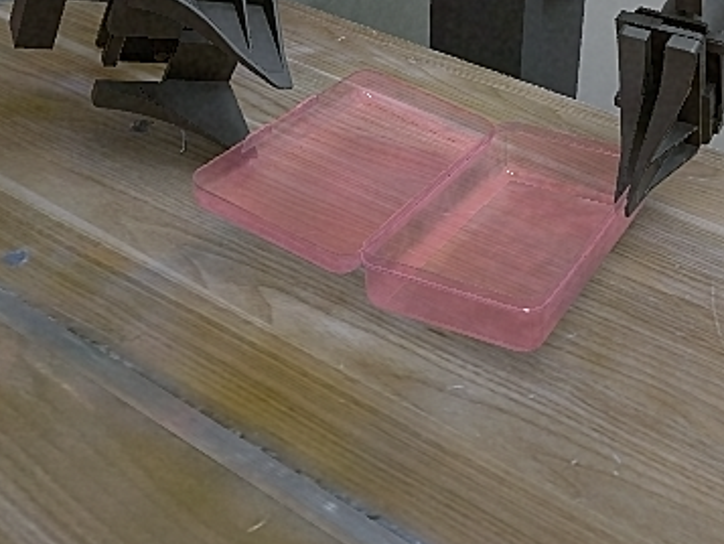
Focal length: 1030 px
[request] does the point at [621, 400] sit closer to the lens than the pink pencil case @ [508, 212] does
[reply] Yes
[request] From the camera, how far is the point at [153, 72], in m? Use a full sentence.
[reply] From the lens, the point at [153, 72] is about 0.939 m away.
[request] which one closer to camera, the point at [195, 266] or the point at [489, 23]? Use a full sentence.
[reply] Checking the point at [195, 266] against the point at [489, 23], the one with less depth is the point at [195, 266].
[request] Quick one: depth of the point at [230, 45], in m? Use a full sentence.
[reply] The camera depth at the point at [230, 45] is 0.718 m.
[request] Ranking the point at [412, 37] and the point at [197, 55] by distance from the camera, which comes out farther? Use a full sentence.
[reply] Between the point at [412, 37] and the point at [197, 55], the object deeper in the scene is the point at [412, 37].
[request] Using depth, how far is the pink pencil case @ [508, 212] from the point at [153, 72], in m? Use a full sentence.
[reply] The actual distance between the pink pencil case @ [508, 212] and the point at [153, 72] is close to 0.377 m.
